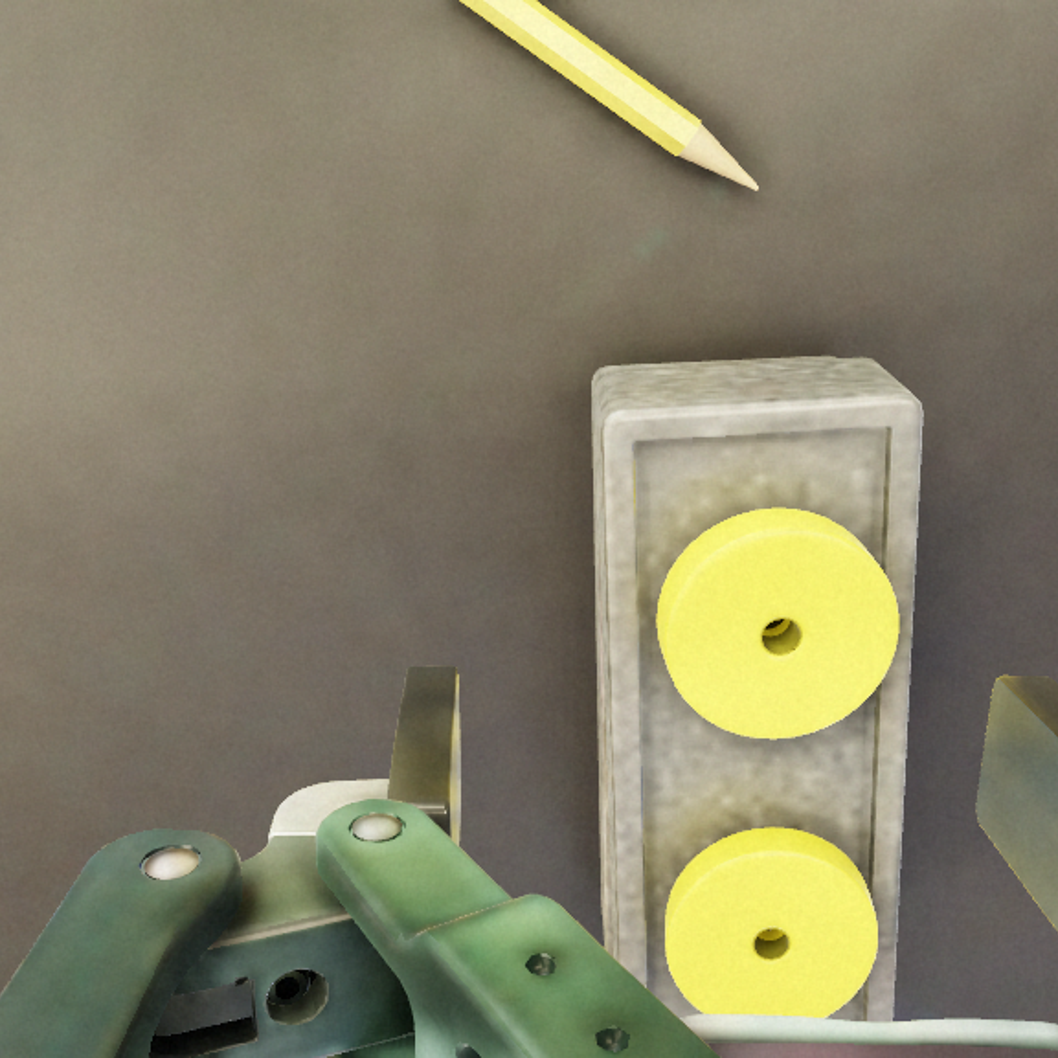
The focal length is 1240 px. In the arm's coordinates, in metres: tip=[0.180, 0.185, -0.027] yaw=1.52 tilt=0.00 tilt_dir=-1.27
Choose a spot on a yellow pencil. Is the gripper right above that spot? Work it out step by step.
Yellow pencil: pixel (686, 144)
Spot straight below the gripper: (690, 642)
Error right in the picture ≈ 0.003 m
Error up in the picture ≈ 0.073 m
Picture right, in the arm's axes = (cos(yaw), sin(yaw)) = (cos(1.52), sin(1.52)) = (0.051, 0.999)
Picture up, in the arm's axes = (-sin(yaw), cos(yaw)) = (-0.999, 0.051)
Move = error right · picture right + error up · picture up = 0.003 · (0.051, 0.999) + 0.073 · (-0.999, 0.051) = (-0.073, 0.007) m
Goal = tip + move = (0.180, 0.185) + (-0.073, 0.007) = (0.107, 0.192) m
Distance to move = √((-0.073)² + 0.007²) = 0.073 m
Lined up (within 0.02 m)? 0.073 ≥ 0.02, so no
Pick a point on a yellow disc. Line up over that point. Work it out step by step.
Yellow disc: pixel (821, 900)
Spot straight below the gripper: (690, 642)
Error right in the picture ≈ 0.024 m
Error up in the picture ≈ -0.046 m
Picture right, in the arm's axes = (cos(yaw), sin(yaw)) = (cos(1.52), sin(1.52)) = (0.051, 0.999)
Picture up, in the arm's axes = (-sin(yaw), cos(yaw)) = (-0.999, 0.051)
Move = error right · picture right + error up · picture up = 0.024 · (0.051, 0.999) + (-0.046) · (-0.999, 0.051) = (0.047, 0.022) m
Goal = tip + move = (0.180, 0.185) + (0.047, 0.022) = (0.227, 0.207) m
Distance to move = √(0.047² + 0.022²) = 0.052 m
Lined up before moving (within 0.02 m)? 0.052 ≥ 0.02, so no
